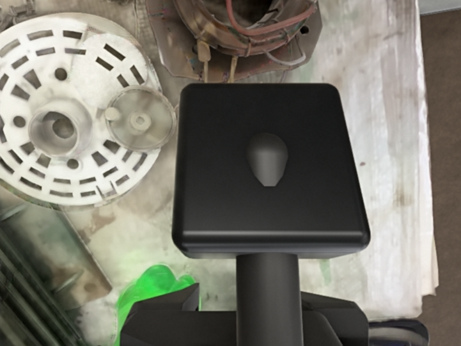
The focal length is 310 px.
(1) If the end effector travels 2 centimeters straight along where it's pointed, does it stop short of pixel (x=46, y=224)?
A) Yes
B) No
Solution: A
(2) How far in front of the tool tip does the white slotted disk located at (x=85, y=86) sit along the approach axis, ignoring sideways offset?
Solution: 1.2 centimeters.
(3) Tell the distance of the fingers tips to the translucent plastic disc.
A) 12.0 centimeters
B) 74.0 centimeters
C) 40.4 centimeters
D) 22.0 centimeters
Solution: A
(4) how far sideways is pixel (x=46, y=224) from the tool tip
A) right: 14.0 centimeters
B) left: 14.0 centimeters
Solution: B
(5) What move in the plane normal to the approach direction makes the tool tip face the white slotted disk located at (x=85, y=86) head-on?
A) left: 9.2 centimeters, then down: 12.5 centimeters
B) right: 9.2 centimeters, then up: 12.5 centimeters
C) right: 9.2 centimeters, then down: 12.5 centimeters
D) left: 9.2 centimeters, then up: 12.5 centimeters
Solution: D
